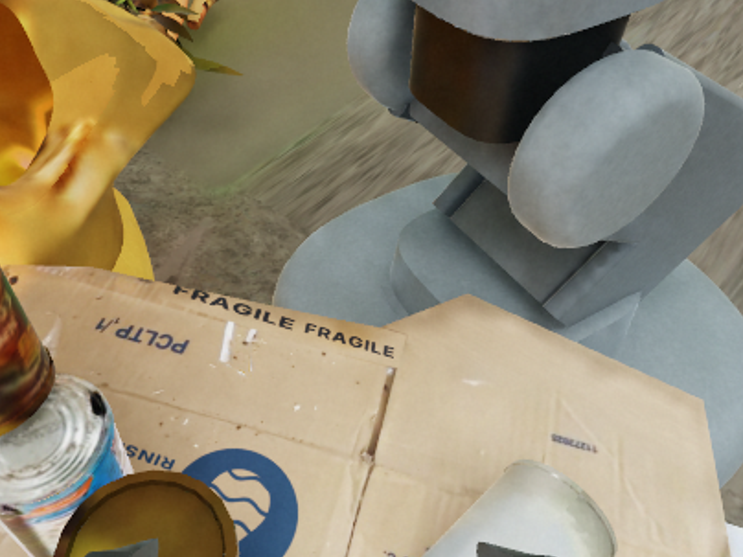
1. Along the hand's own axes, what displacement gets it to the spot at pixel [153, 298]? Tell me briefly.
Roughly 12.9 cm left, 10.0 cm up and 32.7 cm forward.
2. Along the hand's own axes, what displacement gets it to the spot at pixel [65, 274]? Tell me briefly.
Roughly 21.2 cm left, 12.2 cm up and 34.5 cm forward.
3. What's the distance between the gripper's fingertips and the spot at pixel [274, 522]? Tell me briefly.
roughly 21.2 cm
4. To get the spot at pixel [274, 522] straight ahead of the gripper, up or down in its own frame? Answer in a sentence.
In the tool frame, pointing straight at the spot at pixel [274, 522] requires the gripper to move down.
